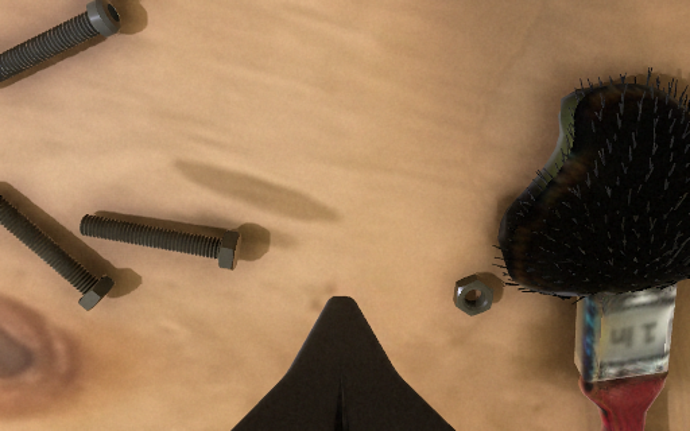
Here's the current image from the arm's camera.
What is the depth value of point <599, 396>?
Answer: 164 mm
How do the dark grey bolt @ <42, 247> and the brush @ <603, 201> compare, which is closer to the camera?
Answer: the brush
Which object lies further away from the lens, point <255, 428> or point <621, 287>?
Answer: point <621, 287>
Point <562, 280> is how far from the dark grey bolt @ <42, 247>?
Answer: 132 mm
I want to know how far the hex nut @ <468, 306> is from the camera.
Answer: 172 mm
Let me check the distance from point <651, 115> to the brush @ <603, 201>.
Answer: 22 mm
